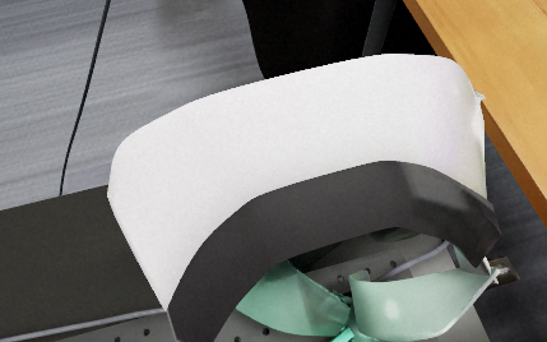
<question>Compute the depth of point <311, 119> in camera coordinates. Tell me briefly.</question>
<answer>Looks like 5.1 inches.</answer>
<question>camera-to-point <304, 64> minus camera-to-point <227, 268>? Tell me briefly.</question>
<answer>36.3 inches farther.</answer>
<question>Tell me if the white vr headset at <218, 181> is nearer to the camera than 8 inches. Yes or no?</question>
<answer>Yes.</answer>
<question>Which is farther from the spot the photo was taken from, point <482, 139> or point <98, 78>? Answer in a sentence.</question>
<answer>Point <98, 78> is deeper.</answer>
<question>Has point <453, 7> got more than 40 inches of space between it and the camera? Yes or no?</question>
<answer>No.</answer>
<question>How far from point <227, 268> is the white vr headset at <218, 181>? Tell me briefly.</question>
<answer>Looks like 1.4 inches.</answer>
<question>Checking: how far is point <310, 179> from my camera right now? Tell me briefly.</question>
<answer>5.4 inches.</answer>
